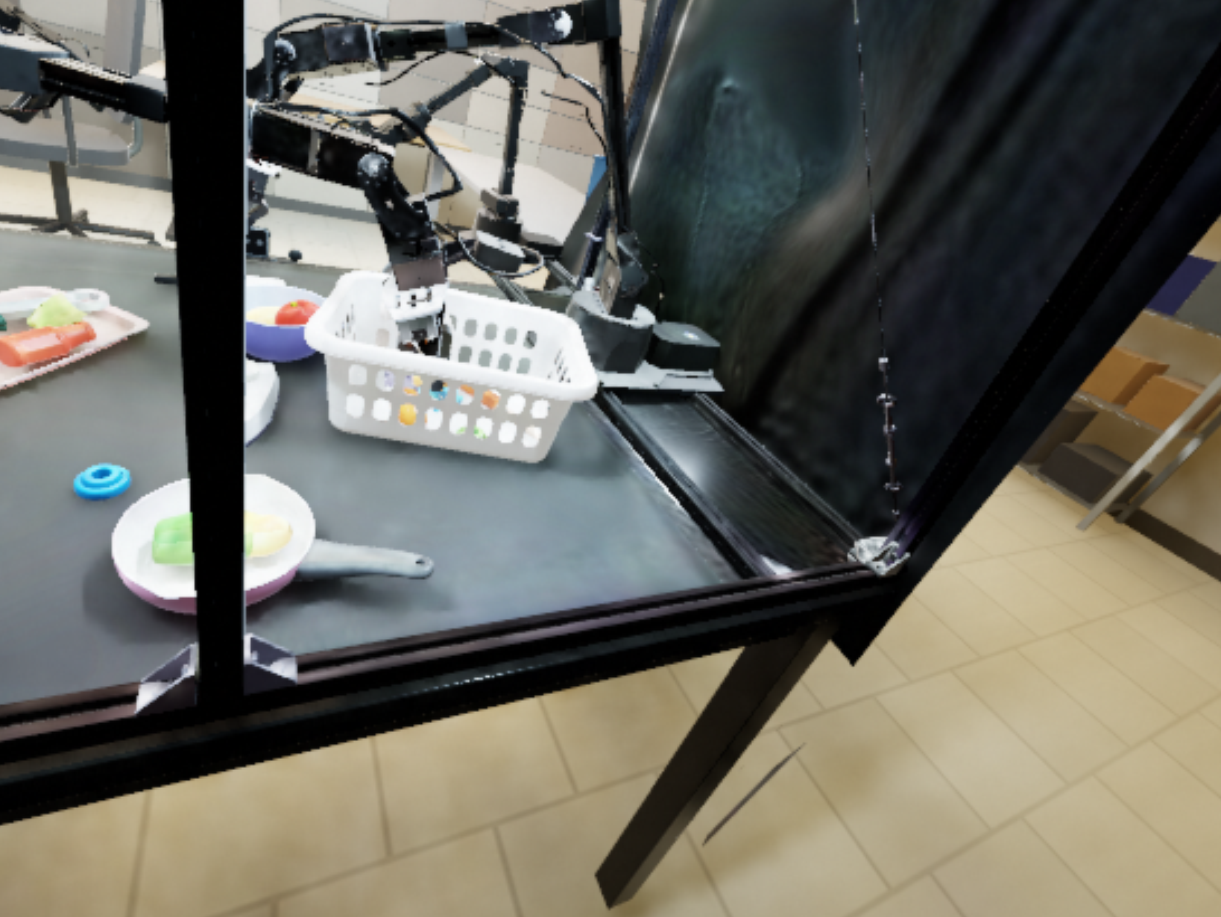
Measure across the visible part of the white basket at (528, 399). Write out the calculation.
Actual size ≈ 26.1 cm
Edges: (308, 343), (596, 391)
Apparent size = √((596 - 308)² + (391 - 343)²) = 292 px
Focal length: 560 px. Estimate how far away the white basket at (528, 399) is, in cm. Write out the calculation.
Distance = focal length · actual size / apparent size = 560 · 26.1 / 292 = 50.1 cm
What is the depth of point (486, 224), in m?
1.18
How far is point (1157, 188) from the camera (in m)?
0.39
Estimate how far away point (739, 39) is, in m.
0.80
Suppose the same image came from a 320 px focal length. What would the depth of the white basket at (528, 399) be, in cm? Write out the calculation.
Distance = focal length · actual size / apparent size = 320 · 26.1 / 292 = 28.6 cm
